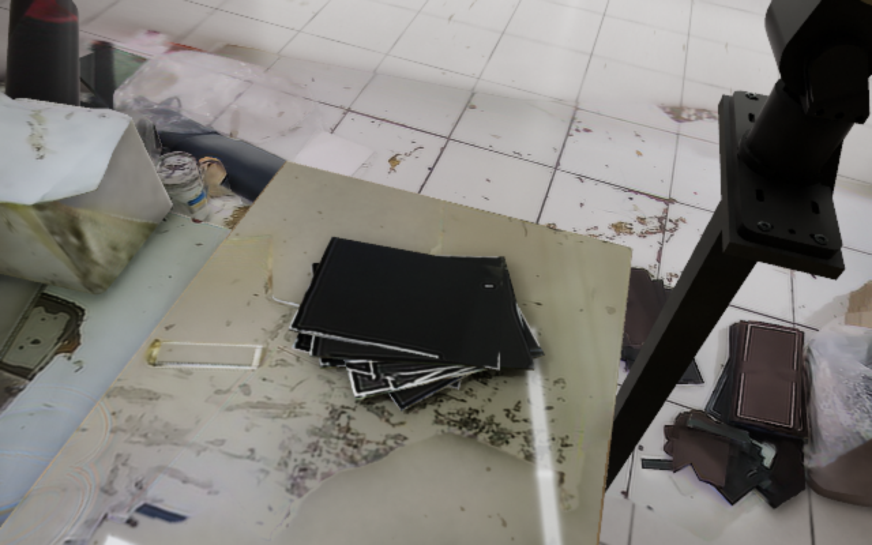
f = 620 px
**Can you estimate how long the black rectangular panels at pixel (367, 284) is (cm)?**
about 11.9 cm

**What is the distance between the camera and the black rectangular panels at pixel (367, 284) (cm)?**
about 38.3 cm

